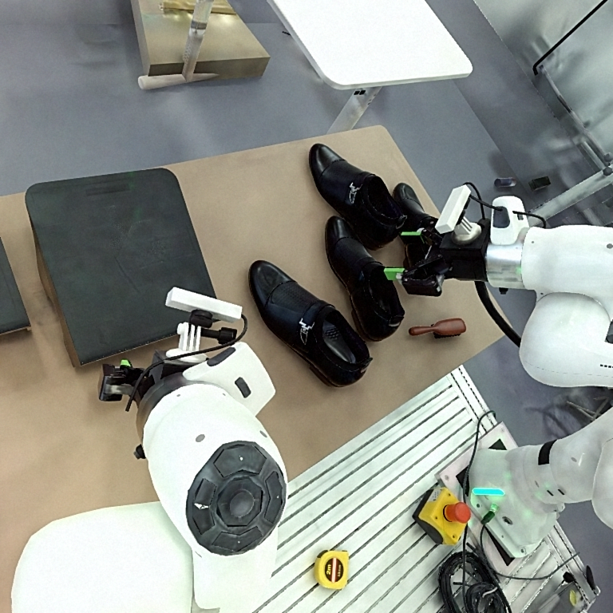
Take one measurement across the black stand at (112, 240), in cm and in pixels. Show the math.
Real span ≈ 25.1 cm
Edge pixels: (91, 176), (146, 344)
Apparent span = √((146 - 91)² + (344 - 176)²) = 177 px
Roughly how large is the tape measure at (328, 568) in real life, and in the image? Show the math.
Real span ≈ 6.1 cm
Edge pixels: (313, 568), (347, 570)
Apparent span = √((347 - 313)² + (570 - 568)²) = 34 px
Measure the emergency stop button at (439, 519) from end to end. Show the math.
Real span ≈ 9.3 cm
Edge pixels: (427, 534), (457, 498)
Apparent span = √((457 - 427)² + (534 - 498)²) = 47 px
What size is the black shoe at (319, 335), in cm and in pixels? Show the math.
Real span ≈ 27.3 cm
Edge pixels: (250, 266), (361, 377)
Apparent span = √((361 - 250)² + (377 - 266)²) = 157 px
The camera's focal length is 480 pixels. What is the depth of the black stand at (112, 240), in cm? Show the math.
Depth = focal length · real span / apparent span = 480 · 25.1 / 177 = 68.1 cm
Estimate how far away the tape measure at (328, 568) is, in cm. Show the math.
Depth = focal length · real span / apparent span = 480 · 6.1 / 34 = 86.1 cm
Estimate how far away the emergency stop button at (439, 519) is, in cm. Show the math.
Depth = focal length · real span / apparent span = 480 · 9.3 / 47 = 95.0 cm
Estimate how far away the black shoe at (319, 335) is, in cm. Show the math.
Depth = focal length · real span / apparent span = 480 · 27.3 / 157 = 83.5 cm
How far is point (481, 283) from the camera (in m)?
0.82
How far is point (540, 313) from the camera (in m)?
0.65
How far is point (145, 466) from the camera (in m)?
0.68
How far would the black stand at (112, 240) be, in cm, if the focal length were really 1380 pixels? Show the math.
Depth = focal length · real span / apparent span = 1380 · 25.1 / 177 = 195.7 cm
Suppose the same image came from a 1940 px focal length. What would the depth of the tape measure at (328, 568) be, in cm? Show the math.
Depth = focal length · real span / apparent span = 1940 · 6.1 / 34 = 348.1 cm
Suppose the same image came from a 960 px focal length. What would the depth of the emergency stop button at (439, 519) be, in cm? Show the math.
Depth = focal length · real span / apparent span = 960 · 9.3 / 47 = 190.0 cm
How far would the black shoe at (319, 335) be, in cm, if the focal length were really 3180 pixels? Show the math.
Depth = focal length · real span / apparent span = 3180 · 27.3 / 157 = 553.0 cm
